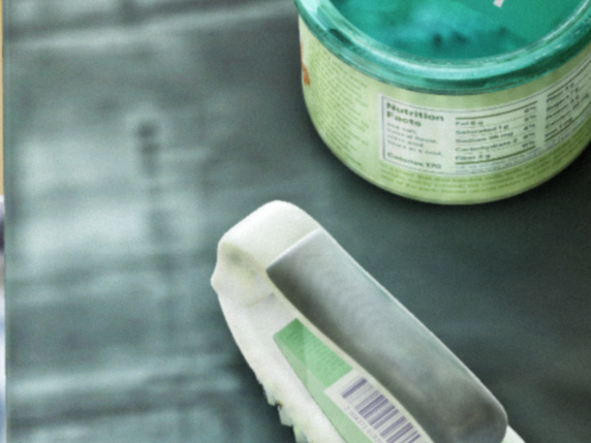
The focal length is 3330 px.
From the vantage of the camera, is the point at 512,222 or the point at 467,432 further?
the point at 512,222

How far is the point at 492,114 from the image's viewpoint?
33.23 inches

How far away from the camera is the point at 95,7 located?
918 mm

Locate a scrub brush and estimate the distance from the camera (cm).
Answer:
(330, 361), 82.5 cm

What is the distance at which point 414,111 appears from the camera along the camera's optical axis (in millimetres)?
844

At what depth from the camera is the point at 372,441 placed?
813mm

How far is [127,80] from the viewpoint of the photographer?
905mm

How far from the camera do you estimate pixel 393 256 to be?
0.873 meters

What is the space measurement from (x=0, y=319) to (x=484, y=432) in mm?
450

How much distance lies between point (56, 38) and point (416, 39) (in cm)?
12.5

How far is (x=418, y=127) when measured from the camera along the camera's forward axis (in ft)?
2.791

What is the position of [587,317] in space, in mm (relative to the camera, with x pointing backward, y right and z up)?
(-862, 75, -25)

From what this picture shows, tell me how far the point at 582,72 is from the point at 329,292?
0.104 metres

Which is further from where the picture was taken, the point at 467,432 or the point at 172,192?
the point at 172,192

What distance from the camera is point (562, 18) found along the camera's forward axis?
32.86 inches

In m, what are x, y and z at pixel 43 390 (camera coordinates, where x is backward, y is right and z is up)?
(-0.856, -0.065, -0.044)

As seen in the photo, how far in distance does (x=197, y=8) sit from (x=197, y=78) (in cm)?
2.3

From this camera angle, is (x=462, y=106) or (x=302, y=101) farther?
(x=302, y=101)
